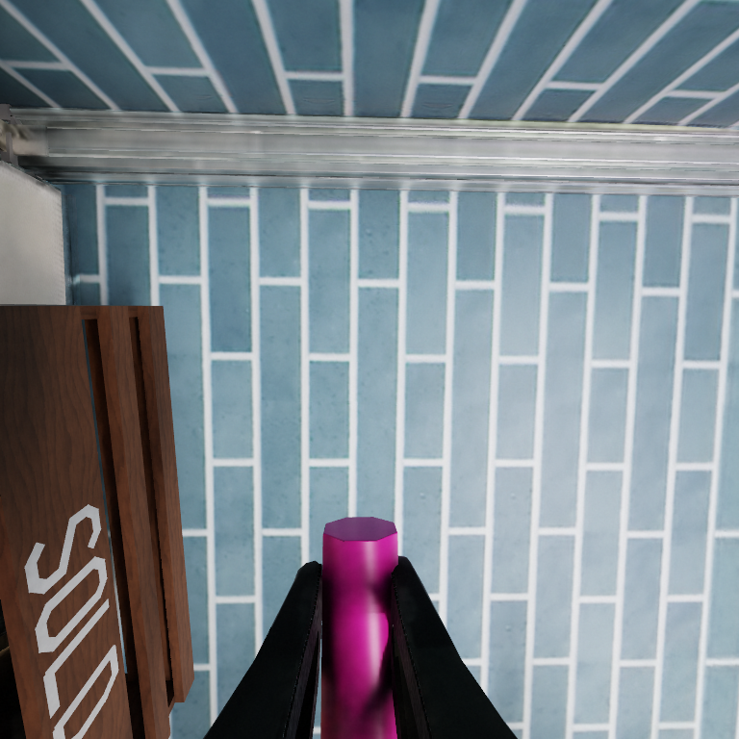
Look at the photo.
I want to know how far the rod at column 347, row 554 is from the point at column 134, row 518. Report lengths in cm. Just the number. 16.1
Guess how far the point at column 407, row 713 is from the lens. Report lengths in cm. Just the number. 7.3
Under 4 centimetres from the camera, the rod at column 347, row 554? no
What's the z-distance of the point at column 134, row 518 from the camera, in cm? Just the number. 18.8
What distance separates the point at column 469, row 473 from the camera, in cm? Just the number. 32.0
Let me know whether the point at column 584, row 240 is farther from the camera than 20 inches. no
